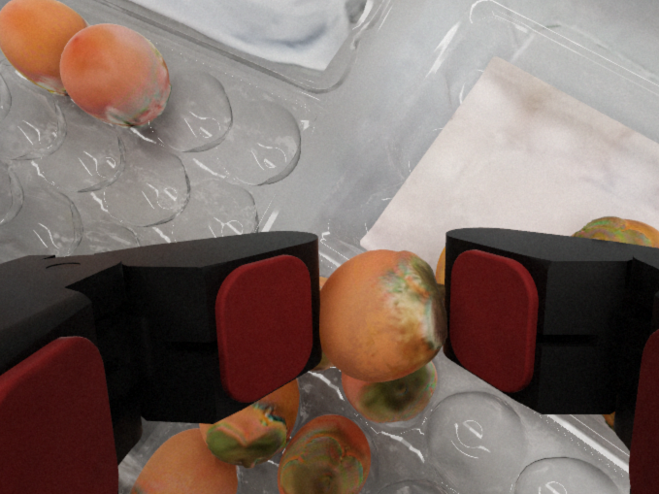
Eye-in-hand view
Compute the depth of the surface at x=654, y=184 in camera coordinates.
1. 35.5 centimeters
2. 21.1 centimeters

2. 21.1 centimeters

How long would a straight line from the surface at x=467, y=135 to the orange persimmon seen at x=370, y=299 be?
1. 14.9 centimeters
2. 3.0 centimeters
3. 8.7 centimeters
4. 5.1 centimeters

1. 14.9 centimeters

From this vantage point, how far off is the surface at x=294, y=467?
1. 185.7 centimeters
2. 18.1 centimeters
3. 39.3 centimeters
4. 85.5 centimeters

2. 18.1 centimeters

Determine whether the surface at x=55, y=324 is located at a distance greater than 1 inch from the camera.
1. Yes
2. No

1. Yes

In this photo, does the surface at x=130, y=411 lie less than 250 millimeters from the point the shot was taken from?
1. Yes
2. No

1. Yes

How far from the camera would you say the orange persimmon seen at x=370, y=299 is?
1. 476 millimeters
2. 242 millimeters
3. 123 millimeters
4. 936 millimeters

3. 123 millimeters

